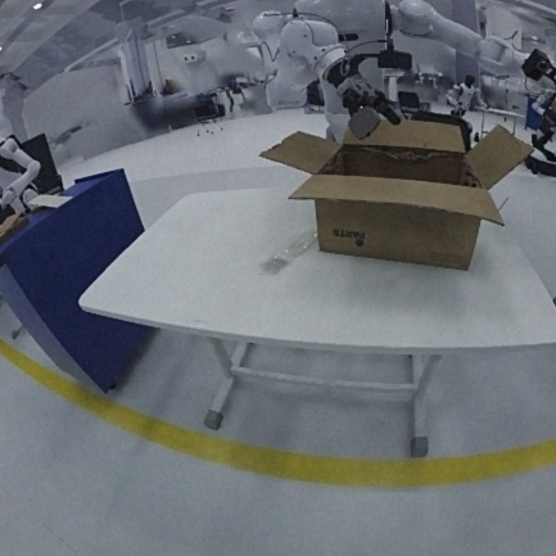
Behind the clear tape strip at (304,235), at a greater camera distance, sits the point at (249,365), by 23.8 inches.
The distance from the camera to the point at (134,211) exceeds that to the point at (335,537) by 21.7 inches.
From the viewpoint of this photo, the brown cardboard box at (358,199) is 14.0 inches away.
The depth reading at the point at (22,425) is 37.8 inches.
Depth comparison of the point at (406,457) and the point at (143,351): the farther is the point at (143,351).
